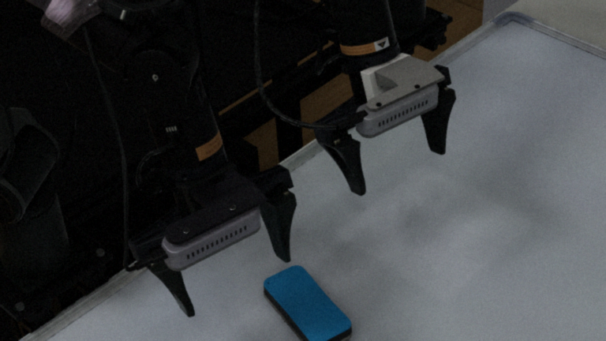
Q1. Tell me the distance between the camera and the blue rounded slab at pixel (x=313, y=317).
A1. 42.2 inches

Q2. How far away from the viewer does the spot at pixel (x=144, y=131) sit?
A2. 53.2 inches

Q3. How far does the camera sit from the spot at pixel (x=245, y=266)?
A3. 45.5 inches

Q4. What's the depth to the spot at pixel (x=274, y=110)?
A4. 38.8 inches

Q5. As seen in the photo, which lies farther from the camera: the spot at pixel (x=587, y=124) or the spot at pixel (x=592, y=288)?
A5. the spot at pixel (x=587, y=124)

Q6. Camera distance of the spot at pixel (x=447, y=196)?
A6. 48.3 inches

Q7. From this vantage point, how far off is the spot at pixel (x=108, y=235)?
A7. 60.7 inches

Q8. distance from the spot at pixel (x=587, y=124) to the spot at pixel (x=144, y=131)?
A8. 22.2 inches

